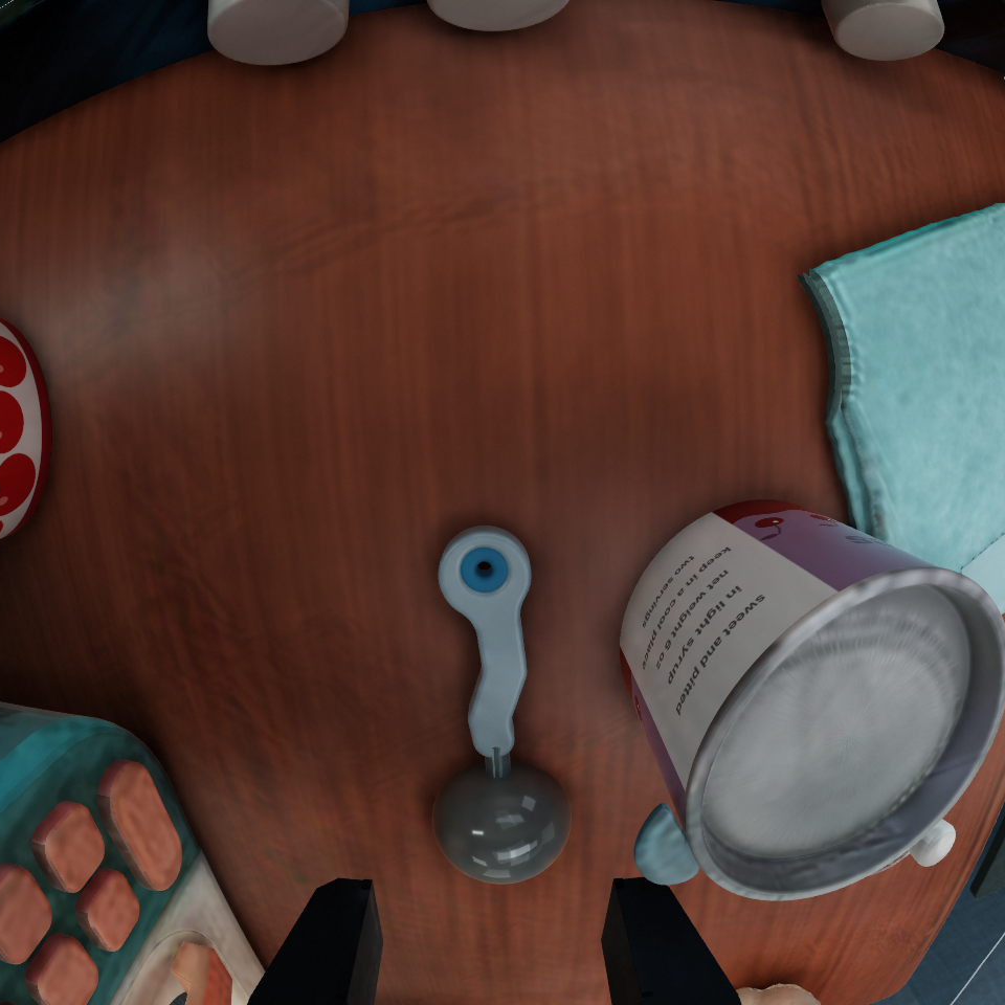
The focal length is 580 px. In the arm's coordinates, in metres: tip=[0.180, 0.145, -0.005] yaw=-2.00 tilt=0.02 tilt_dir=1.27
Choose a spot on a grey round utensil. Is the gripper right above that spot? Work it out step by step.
Grey round utensil: pixel (527, 820)
Where the gripper would land: (493, 868)
Gap right in the picture ≈ 0.008 m
Gap up in the picture ≈ 0.012 m
Picture right, in the arm's axes = (cos(yaw), sin(yaw)) = (cos(-2.00), sin(-2.00)) = (-0.416, -0.909)
Picture up, in the arm's axes = (-sin(yaw), cos(yaw)) = (0.909, -0.416)
Move = gap right · picture right + gap up · picture up = 0.008 · (-0.416, -0.909) + 0.012 · (0.909, -0.416) = (0.008, -0.012) m
Goal = tip + move = (0.180, 0.145) + (0.008, -0.012) = (0.188, 0.133) m
Length of the move = √(0.008² + (-0.012)²) = 0.014 m
Lined up (within 0.02 m)? 0.014 < 0.02, so yes
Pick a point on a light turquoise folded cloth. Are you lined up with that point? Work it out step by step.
Light turquoise folded cloth: pixel (919, 403)
Where the gripper would land: (493, 868)
Gap right in the picture ≈ 0.096 m
Gap up in the picture ≈ 0.109 m
Picture right, in the arm's axes = (cos(yaw), sin(yaw)) = (cos(-2.00), sin(-2.00)) = (-0.416, -0.909)
Picture up, in the arm's axes = (-sin(yaw), cos(yaw)) = (0.909, -0.416)
Move = gap right · picture right + gap up · picture up = 0.096 · (-0.416, -0.909) + 0.109 · (0.909, -0.416) = (0.059, -0.133) m
Goal = tip + move = (0.180, 0.145) + (0.059, -0.133) = (0.239, 0.012) m
Length of the move = √(0.059² + (-0.133)²) = 0.145 m
Lined up (within 0.02 m)? 0.145 ≥ 0.02, so no
